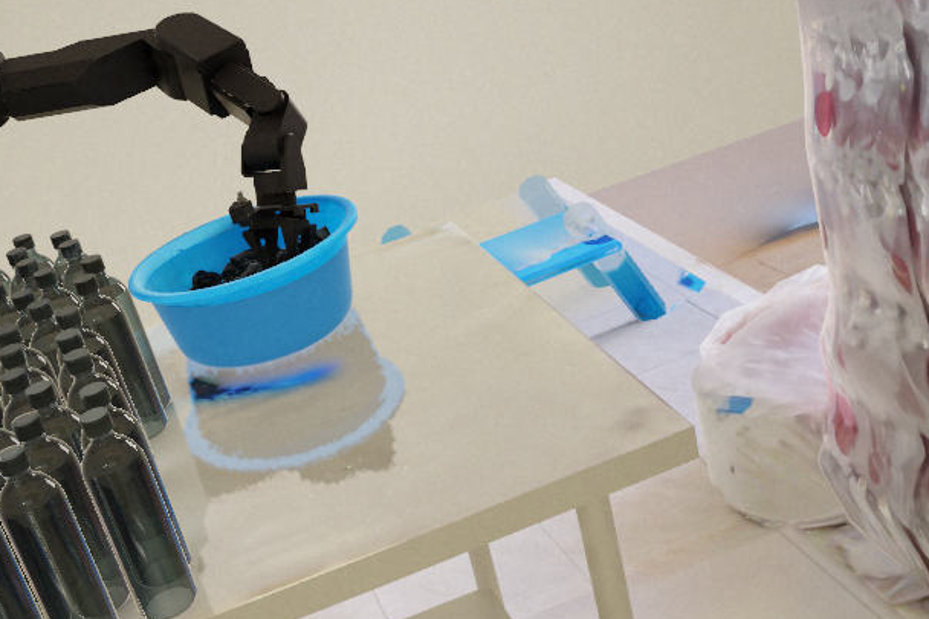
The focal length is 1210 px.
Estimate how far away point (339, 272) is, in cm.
167.3
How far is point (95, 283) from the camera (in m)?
1.478
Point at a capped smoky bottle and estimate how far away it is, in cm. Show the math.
Location: (107, 486)
Edge pixels: (107, 538), (168, 513)
Size in the image = √((168 − 107)² + (538 − 513)²) = 66 px
Actual size ≈ 6.2 cm
Distance = focal length × actual size ÷ size in the image = 1210 × 6.2 ÷ 66 = 113.7 cm
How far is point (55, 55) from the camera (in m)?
1.876
